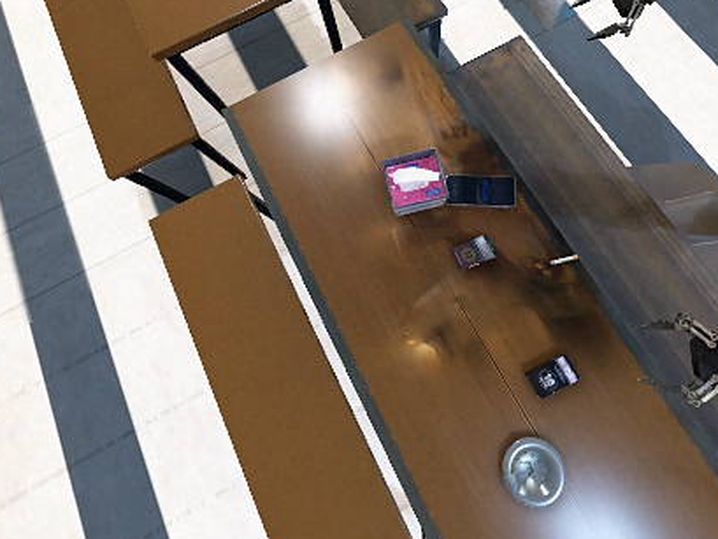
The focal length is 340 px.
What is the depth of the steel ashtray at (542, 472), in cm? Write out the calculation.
Actual span ≈ 12.6 cm
Endpoints: (502, 472), (565, 472)
Apparent span = 565 − 502 = 63 px
Depth = focal length × actual span / apparent span = 340 × 12.6 / 63 = 68.0 cm
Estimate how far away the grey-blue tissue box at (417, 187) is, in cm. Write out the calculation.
Actual span ≈ 13.8 cm
Endpoints: (409, 153), (423, 209)
Apparent span = √((423 − 409)² + (209 − 153)²) = 58 px
Depth = focal length × actual span / apparent span = 340 × 13.8 / 58 = 80.9 cm
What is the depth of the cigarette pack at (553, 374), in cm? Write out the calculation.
Actual span ≈ 9.9 cm
Endpoints: (531, 386), (572, 365)
Apparent span = √((572 − 531)² + (386 − 365)²) = 46 px
Depth = focal length × actual span / apparent span = 340 × 9.9 / 46 = 73.2 cm
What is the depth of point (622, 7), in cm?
73.0
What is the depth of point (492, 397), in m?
0.751
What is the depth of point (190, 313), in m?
1.137
